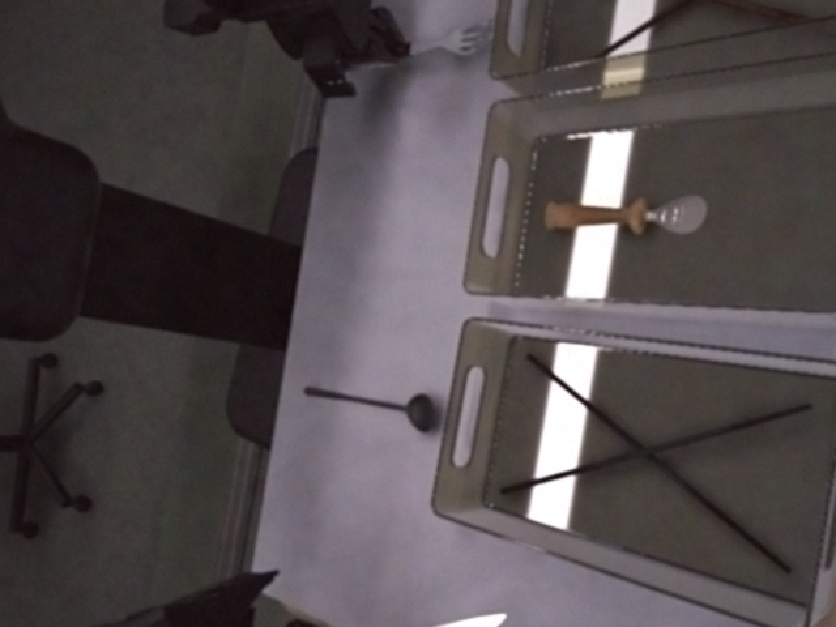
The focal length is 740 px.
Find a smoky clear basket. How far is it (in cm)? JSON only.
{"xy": [797, 515], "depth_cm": 47.5}
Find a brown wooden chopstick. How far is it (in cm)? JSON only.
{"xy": [784, 17], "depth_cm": 51.2}
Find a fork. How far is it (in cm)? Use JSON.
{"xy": [455, 43], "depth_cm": 68.8}
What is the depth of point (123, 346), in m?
2.261
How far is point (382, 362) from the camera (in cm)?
71.9
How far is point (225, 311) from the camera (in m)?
1.007
